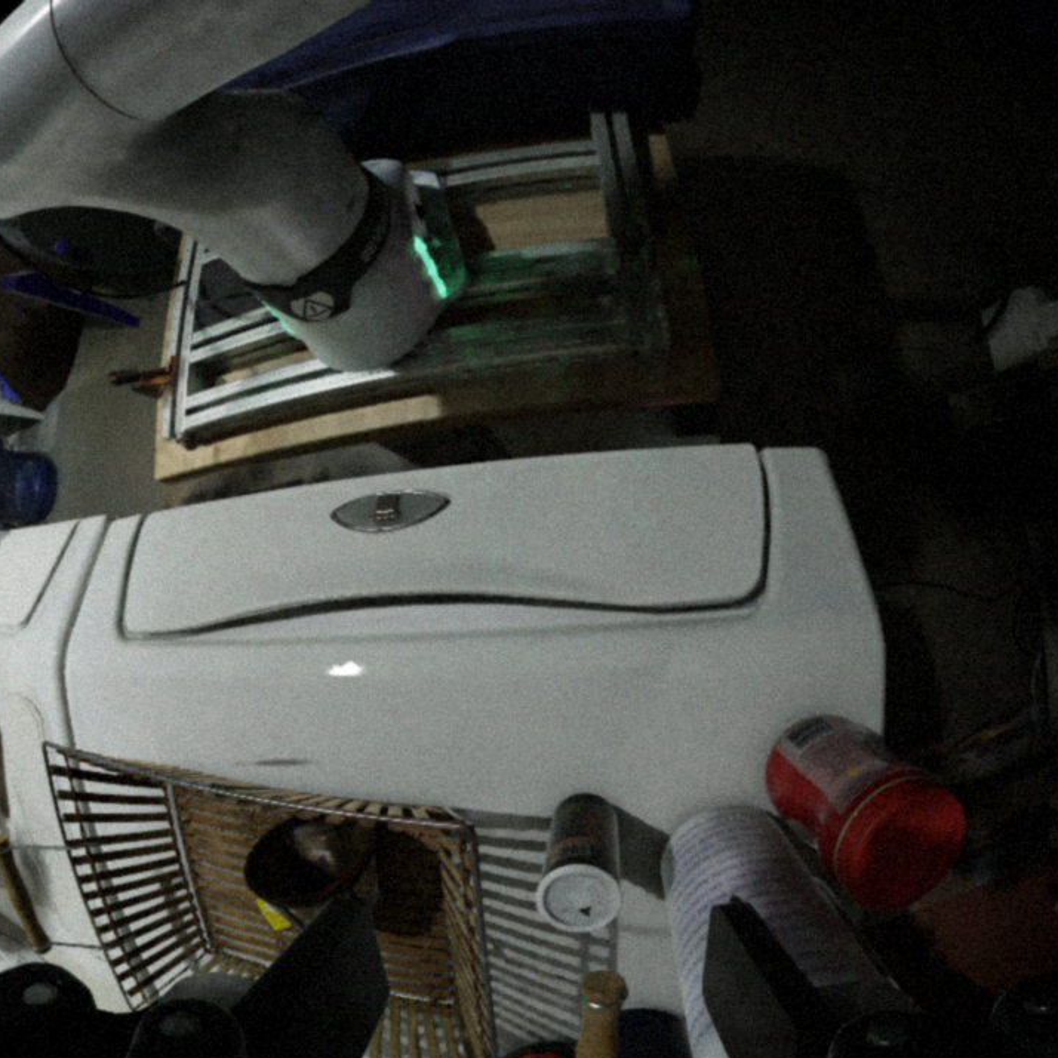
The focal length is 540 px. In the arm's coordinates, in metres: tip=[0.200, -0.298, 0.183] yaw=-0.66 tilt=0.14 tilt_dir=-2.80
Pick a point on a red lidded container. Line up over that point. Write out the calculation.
Red lidded container: at (836, 771)
Where the gripper would land: (582, 681)
Gap right in the picture ≈ 0.130 m
Gap up in the picture ≈ -0.034 m
Picture right, in the arm's axes = (cos(yaw), sin(yaw)) = (cos(-0.66), sin(-0.66)) = (0.790, -0.613)
Picture up, in the arm's axes = (-sin(yaw), cos(yaw)) = (0.613, 0.790)
Move = gap right · picture right + gap up · picture up = 0.130 · (0.790, -0.613) + (-0.034) · (0.613, 0.790) = (0.082, -0.107) m
Goal = tip + move = (0.200, -0.298) + (0.082, -0.107) = (0.282, -0.405) m
Length of the move = √(0.082² + (-0.107)²) = 0.135 m
Lined up before the move (within 0.02 m)? 0.135 ≥ 0.02, so no
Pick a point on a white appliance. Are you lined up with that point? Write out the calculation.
White appliance: at (686, 523)
Where the gripper would land: (582, 681)
Gap right in the picture ≈ 0.069 m
Gap up in the picture ≈ 0.098 m
Picture right, in the arm's axes = (cos(yaw), sin(yaw)) = (cos(-0.66), sin(-0.66)) = (0.790, -0.613)
Picture up, in the arm's axes = (-sin(yaw), cos(yaw)) = (0.613, 0.790)
Move = gap right · picture right + gap up · picture up = 0.069 · (0.790, -0.613) + 0.098 · (0.613, 0.790) = (0.115, 0.035) m
Goal = tip + move = (0.200, -0.298) + (0.115, 0.035) = (0.315, -0.263) m
Length of the move = √(0.115² + 0.035²) = 0.120 m
Lined up (within 0.02 m)? 0.120 ≥ 0.02, so no
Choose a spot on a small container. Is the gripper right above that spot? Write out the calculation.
Small container: at (577, 897)
Where the gripper would land: (582, 681)
Gap right in the picture ≈ 0.001 m
Gap up in the picture ≈ -0.091 m
Picture right, in the arm's axes = (cos(yaw), sin(yaw)) = (cos(-0.66), sin(-0.66)) = (0.790, -0.613)
Picture up, in the arm's axes = (-sin(yaw), cos(yaw)) = (0.613, 0.790)
Move = gap right · picture right + gap up · picture up = 0.001 · (0.790, -0.613) + (-0.091) · (0.613, 0.790) = (-0.055, -0.073) m
Goal = tip + move = (0.200, -0.298) + (-0.055, -0.073) = (0.145, -0.371) m
Length of the move = √((-0.055)² + (-0.073)²) = 0.091 m
Lined up (within 0.02 m)? 0.091 ≥ 0.02, so no
